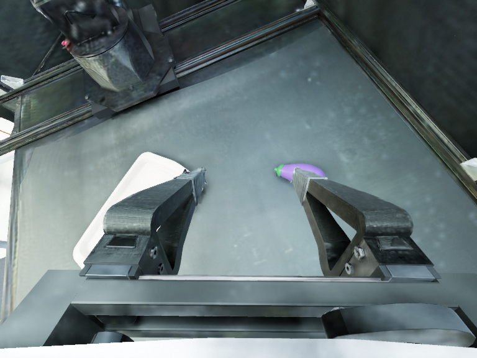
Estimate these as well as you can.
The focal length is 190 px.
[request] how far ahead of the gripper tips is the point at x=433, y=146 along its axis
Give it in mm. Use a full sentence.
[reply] Counting only the direction the gripper points, the point at x=433, y=146 is ahead of the jaw tips by 128 millimeters.
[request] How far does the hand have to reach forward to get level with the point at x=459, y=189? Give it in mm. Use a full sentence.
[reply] Only counting the approach direction, the point at x=459, y=189 is forward of the fingertip plane by 73 millimeters.
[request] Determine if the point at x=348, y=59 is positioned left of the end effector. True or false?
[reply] False.
